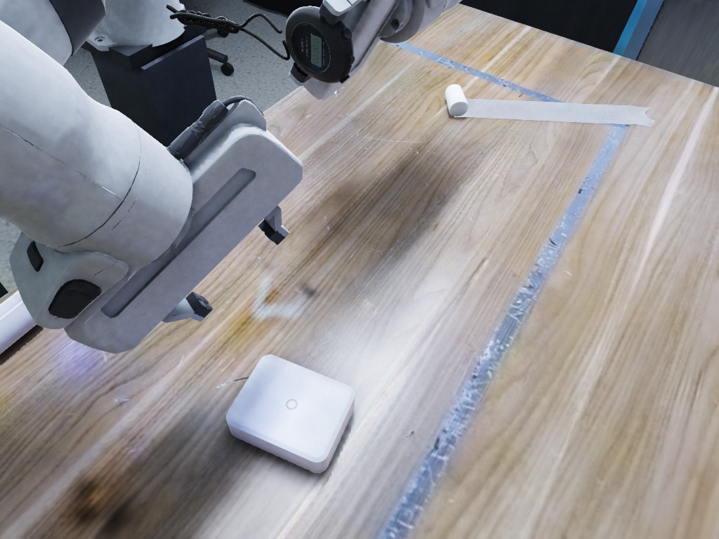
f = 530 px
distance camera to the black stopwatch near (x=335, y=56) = 44.8cm
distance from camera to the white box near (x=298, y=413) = 46.6cm
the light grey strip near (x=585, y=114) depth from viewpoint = 82.9cm
